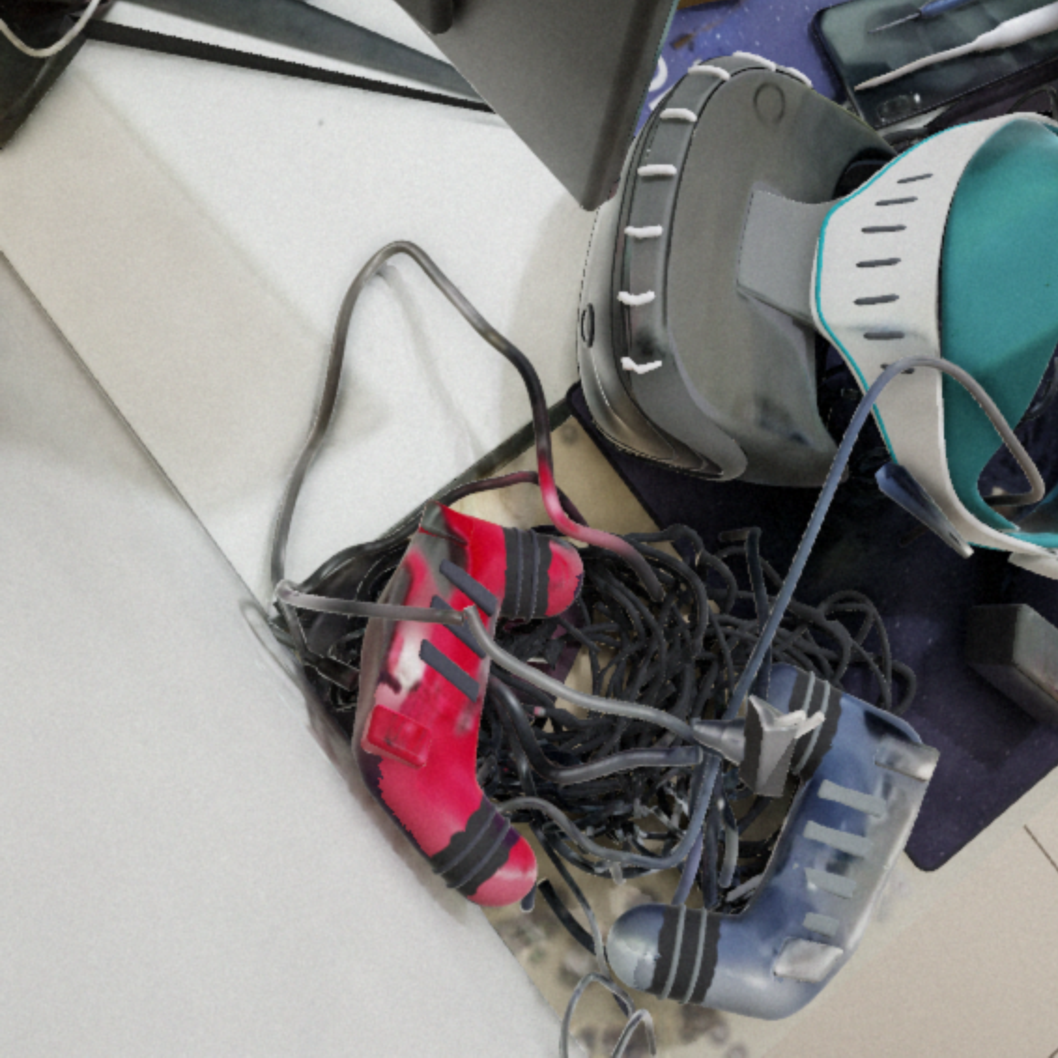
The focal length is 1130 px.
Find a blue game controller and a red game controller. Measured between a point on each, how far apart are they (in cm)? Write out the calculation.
Blue game controller: pixel (787, 922), depth ≈ 48.5 cm
Red game controller: pixel (397, 696), depth ≈ 46.0 cm
Gap across the image ≈ 19.3 cm
Depth gap = 48.5 - 46.0 = 2.5 cm
Total distance = √(gap across the image² + depth gap²) = √(19.3² + 2.5²) = 19.5 cm
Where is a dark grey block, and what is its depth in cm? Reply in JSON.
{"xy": [1042, 660], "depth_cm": 53.2}
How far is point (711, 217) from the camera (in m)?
0.501
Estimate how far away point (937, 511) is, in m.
0.488
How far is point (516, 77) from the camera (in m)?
0.390
